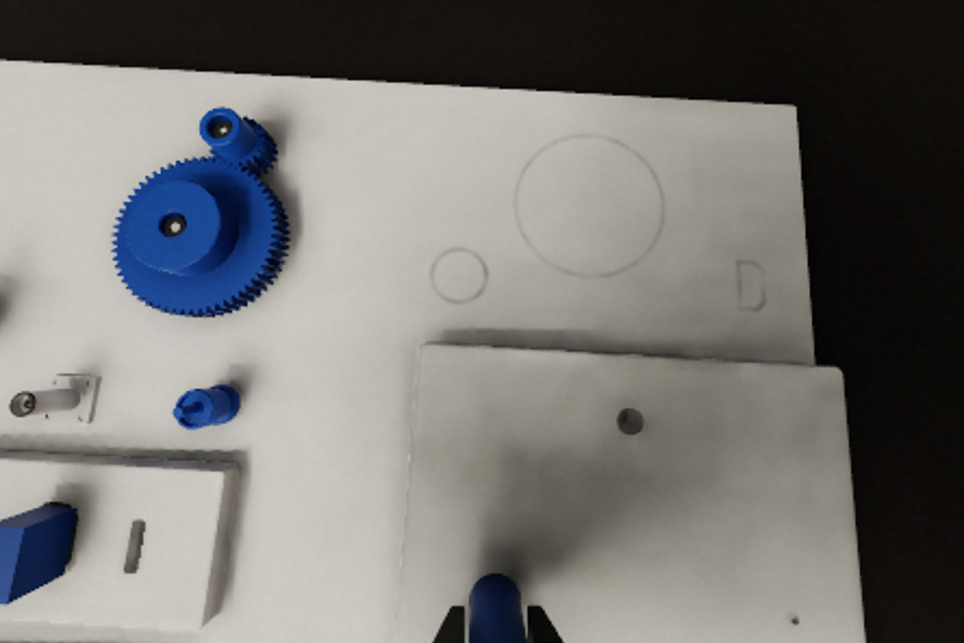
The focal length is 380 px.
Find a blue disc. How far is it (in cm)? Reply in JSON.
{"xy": [198, 263], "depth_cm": 13.4}
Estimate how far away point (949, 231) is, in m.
0.164
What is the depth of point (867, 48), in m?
0.177
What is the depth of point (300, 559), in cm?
13.7
